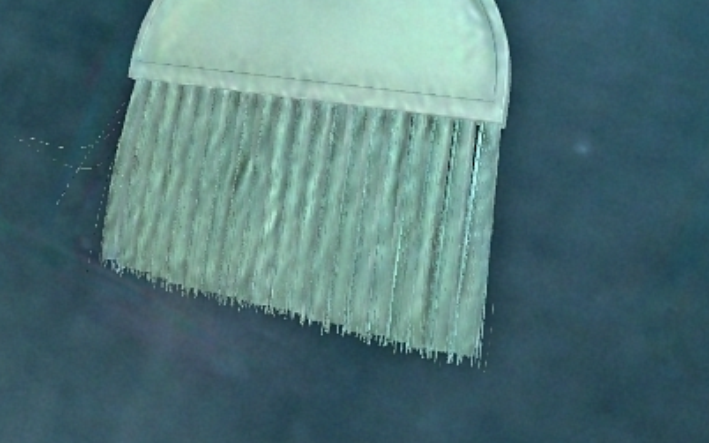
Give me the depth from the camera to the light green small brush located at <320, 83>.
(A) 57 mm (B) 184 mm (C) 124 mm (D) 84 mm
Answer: B
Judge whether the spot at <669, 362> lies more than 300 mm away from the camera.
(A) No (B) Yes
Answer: A
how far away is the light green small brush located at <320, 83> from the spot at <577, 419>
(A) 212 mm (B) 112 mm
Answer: B
